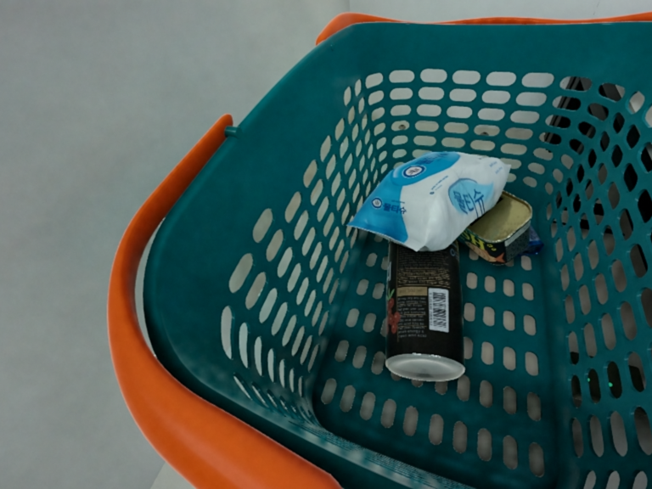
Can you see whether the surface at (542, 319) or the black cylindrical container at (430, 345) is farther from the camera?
the surface at (542, 319)
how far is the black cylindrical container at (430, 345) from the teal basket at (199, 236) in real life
16.9 centimeters
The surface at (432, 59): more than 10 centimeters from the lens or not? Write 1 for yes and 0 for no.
1
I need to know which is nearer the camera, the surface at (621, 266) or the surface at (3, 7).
the surface at (3, 7)
